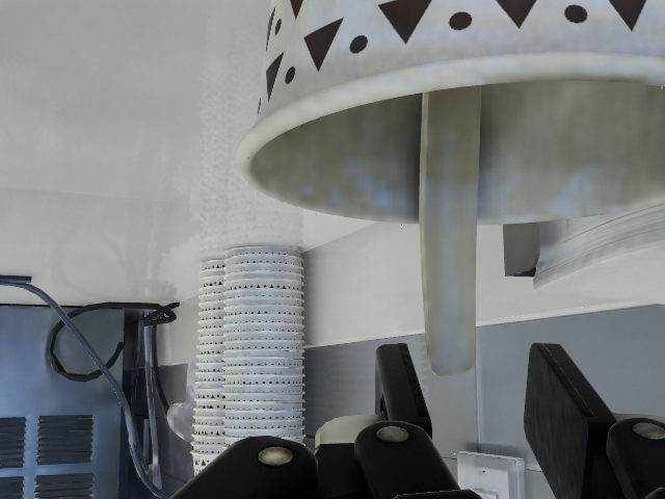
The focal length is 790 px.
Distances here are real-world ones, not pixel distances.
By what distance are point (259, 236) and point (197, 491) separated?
0.695 meters

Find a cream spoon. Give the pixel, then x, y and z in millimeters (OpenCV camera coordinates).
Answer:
[452, 228], at (26, -5, 170)

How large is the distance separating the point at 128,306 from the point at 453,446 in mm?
892

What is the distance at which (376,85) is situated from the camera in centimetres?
9.8

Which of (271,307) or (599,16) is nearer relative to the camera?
(599,16)

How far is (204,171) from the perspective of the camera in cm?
55.4

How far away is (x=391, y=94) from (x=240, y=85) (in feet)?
1.022

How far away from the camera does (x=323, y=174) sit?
0.164 metres

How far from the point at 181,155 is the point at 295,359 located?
37.3cm

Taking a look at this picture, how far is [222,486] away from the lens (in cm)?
10.8

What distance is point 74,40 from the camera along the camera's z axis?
34.4 cm

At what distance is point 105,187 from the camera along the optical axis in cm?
59.8

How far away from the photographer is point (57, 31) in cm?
33.6

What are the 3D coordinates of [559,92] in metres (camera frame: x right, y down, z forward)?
(0.049, -0.034, 0.170)

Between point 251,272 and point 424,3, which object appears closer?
point 424,3

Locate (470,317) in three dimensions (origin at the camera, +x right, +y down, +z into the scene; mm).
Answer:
(30, 15, 174)

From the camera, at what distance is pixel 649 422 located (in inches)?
4.93

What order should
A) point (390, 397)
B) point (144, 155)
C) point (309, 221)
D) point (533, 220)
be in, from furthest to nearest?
point (309, 221), point (144, 155), point (533, 220), point (390, 397)
